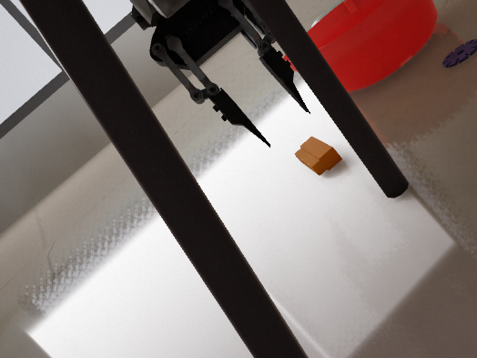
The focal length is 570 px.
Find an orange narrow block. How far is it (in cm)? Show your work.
Location: (313, 156)
Endpoints: (306, 166), (328, 144)
Size in pixels = sqrt((328 - 306)^2 + (166 - 144)^2) = 31 px
Actual size ≈ 2.6 cm
Distance = focal length * actual size / size in pixels = 570 * 2.6 / 31 = 47.8 cm
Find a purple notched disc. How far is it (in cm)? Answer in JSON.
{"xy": [463, 56], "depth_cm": 43.8}
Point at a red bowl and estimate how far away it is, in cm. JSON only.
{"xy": [364, 46], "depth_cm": 51.6}
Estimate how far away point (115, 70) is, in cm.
17.2
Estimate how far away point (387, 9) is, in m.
0.499
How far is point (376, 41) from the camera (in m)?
0.512
